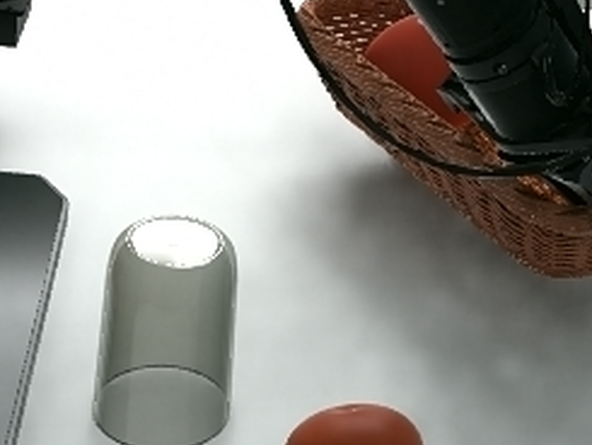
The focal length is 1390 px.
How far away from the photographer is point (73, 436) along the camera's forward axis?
0.694m

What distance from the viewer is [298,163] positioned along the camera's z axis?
95.1cm

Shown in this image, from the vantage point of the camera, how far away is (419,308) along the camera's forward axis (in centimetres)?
81.4

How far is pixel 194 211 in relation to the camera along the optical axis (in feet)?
2.898

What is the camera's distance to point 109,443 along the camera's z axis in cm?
69.1

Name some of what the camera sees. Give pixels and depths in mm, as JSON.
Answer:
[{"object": "grey translucent cup", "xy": [148, 305], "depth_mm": 649}]

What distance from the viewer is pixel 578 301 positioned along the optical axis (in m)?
0.837

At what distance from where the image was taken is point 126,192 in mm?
895

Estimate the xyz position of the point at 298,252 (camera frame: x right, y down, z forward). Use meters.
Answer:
(0.002, 0.018, 0.854)

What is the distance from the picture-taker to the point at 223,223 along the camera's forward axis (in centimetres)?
87.4
